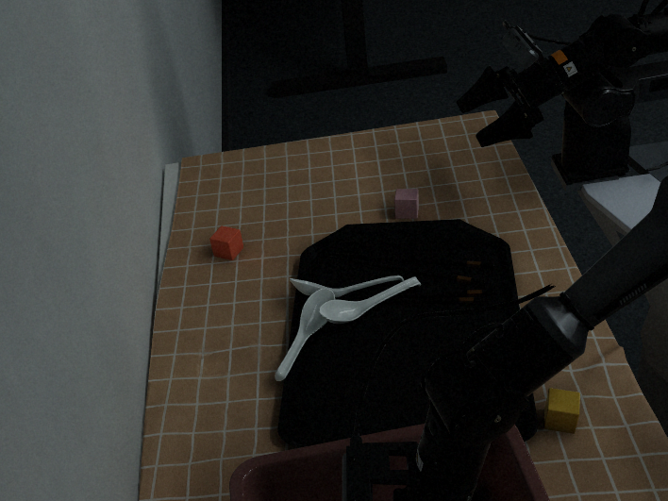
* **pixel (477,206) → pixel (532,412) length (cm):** 43.2
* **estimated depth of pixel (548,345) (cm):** 67.9
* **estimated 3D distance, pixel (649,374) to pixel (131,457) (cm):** 86.4
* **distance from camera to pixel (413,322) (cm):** 117.5
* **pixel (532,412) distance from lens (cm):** 102.1
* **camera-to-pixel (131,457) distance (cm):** 99.9
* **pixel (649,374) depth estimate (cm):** 144.4
